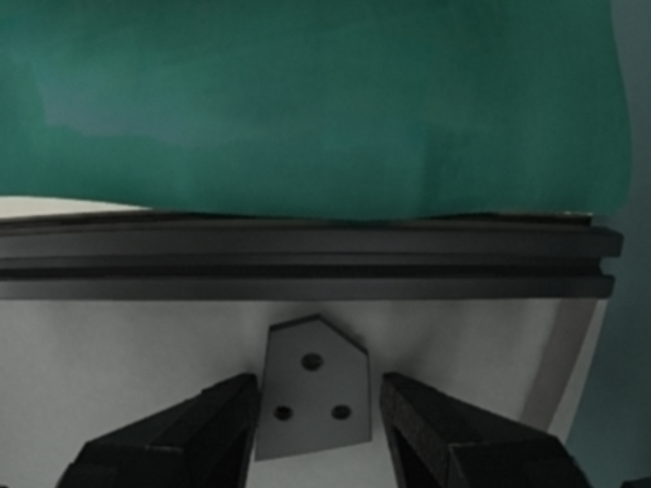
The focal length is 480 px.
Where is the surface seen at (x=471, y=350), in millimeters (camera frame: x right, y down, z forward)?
(48, 34, 150)

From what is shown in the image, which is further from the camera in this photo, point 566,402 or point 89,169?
point 566,402

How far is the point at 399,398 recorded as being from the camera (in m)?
0.13

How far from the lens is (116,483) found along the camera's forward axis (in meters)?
0.07

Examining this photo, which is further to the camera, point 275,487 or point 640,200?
point 275,487

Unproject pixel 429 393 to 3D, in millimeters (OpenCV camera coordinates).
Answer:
(29, 40, 124)

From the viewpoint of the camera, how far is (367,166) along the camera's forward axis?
110mm

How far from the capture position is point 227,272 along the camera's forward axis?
0.397 feet

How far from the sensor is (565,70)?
0.353ft

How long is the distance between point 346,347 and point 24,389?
0.403ft

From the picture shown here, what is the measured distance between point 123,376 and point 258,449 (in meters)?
0.05

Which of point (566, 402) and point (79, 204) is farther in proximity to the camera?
point (79, 204)

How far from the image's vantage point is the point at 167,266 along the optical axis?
0.398 ft

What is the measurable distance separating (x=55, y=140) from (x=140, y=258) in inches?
1.51

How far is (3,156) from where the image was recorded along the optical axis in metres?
0.10

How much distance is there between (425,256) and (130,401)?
0.11m

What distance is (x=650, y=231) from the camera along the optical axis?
0.354ft
